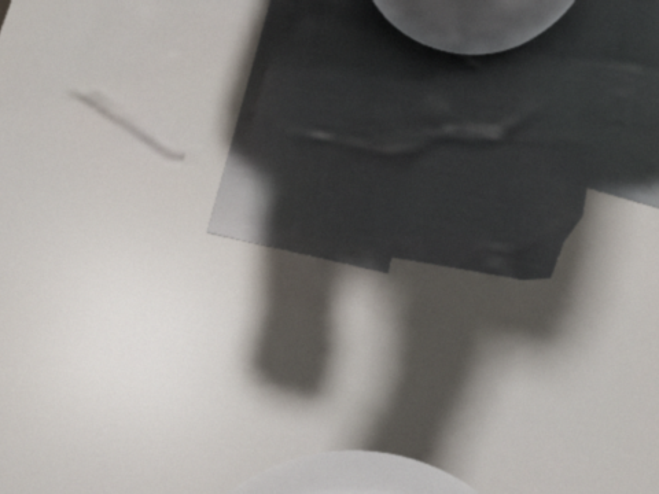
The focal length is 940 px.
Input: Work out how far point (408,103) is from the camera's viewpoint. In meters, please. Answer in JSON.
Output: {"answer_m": 0.253}
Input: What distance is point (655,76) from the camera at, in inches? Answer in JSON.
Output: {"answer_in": 10.1}
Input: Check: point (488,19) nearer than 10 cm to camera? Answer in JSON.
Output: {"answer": false}
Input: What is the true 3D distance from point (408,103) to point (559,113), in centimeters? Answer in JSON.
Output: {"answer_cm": 4.1}
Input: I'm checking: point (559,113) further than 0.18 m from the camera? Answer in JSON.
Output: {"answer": true}
